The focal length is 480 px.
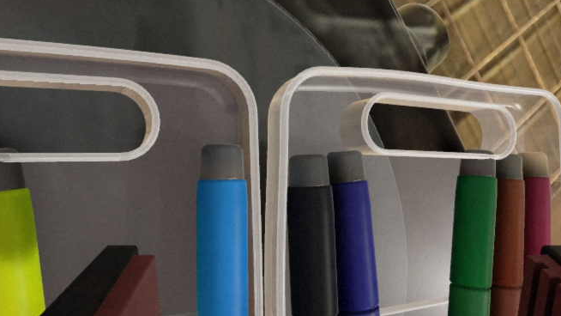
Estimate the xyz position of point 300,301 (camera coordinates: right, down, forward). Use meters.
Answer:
(0.005, 0.035, 0.115)

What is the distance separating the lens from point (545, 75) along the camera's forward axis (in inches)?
10.37

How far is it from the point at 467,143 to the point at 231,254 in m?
0.170

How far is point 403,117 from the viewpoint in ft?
0.524

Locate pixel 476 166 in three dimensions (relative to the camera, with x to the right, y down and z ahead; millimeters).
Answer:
(58, 2, 141)

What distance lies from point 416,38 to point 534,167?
0.059 meters

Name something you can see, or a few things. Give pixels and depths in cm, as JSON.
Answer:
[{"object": "blue cylinder", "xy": [221, 290], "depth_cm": 10.4}]

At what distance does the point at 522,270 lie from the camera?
14.6cm

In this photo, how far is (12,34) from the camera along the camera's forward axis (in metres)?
0.101

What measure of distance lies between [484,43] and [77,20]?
20.4 centimetres

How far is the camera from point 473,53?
0.241 metres

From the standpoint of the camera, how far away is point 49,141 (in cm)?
10.3

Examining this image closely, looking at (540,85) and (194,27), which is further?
(540,85)

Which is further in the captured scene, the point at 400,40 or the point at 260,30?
the point at 400,40

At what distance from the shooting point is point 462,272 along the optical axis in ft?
0.457

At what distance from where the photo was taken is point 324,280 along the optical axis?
11.5 centimetres

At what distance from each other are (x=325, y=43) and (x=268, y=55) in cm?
2.9

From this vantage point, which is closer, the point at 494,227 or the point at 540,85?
the point at 494,227
